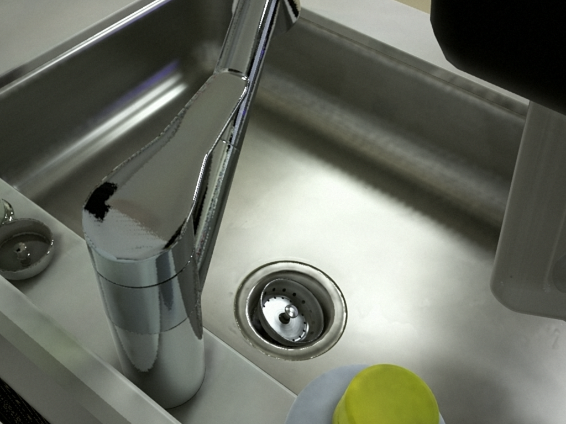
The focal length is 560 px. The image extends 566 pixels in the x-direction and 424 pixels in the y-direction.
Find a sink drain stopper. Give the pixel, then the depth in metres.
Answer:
[9, 250], 0.445 metres

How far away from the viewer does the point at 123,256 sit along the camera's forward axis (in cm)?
24.5

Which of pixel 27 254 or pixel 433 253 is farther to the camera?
pixel 433 253

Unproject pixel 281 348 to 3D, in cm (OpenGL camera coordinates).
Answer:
(-0.2, -14.1, -57.8)

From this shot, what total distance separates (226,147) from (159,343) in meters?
0.133

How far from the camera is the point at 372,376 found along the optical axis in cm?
19.6

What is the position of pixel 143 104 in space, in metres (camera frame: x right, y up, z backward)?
(-0.195, 0.151, -0.772)

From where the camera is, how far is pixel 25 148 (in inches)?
25.79

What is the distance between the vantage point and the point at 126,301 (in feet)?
0.888

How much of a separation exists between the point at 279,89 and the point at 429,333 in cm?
40.4

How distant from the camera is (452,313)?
610mm

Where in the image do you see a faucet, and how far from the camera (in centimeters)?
[140,207], 25.5 centimeters

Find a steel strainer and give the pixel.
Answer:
(288,319)

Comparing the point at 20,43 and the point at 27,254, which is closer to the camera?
the point at 27,254

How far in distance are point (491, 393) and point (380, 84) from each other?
0.383 meters

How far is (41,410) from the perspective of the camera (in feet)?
1.135

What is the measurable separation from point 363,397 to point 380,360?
39.5cm

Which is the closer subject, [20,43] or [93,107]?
[20,43]

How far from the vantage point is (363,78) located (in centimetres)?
72.2

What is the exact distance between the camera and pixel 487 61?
50mm
